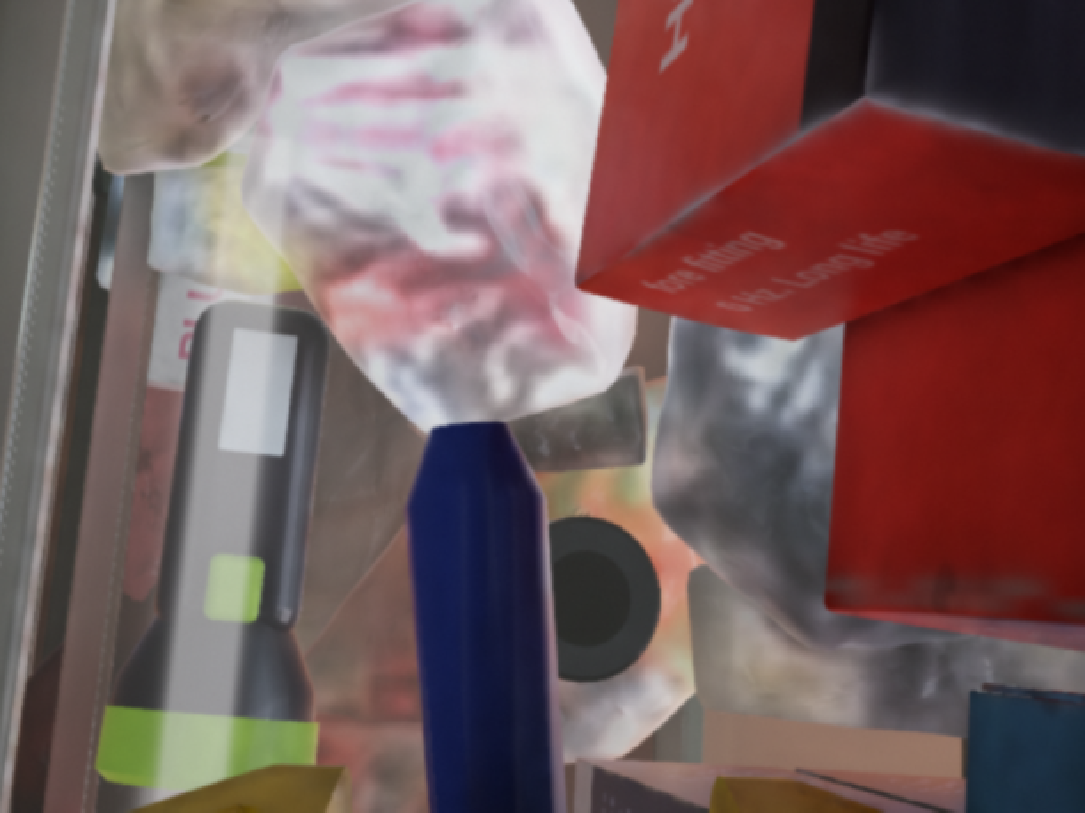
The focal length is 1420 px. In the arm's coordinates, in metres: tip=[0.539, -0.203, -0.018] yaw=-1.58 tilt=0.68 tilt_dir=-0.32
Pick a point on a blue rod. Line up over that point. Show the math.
Blue rod: pixel (487, 684)
Where the gripper would land: below the image
Offset right in the image ≈ -0.001 m
Offset up in the image ≈ 0.009 m
Image right, in the arm's axes = (cos(yaw), sin(yaw)) = (cos(-1.58), sin(-1.58)) = (-0.009, -1.000)
Image up, in the arm's axes = (-sin(yaw), cos(yaw)) = (1.000, -0.009)
Move = offset right × image right + offset up × image up = -0.001 × (-0.009, -1.000) + 0.009 × (1.000, -0.009) = (0.009, 0.001) m
Goal = tip + move = (0.539, -0.203) + (0.009, 0.001) = (0.548, -0.202) m
Distance to move = √(0.009² + 0.001²) = 0.009 m
Lined up to begin with (within 0.02 m)? 0.009 < 0.02, so yes
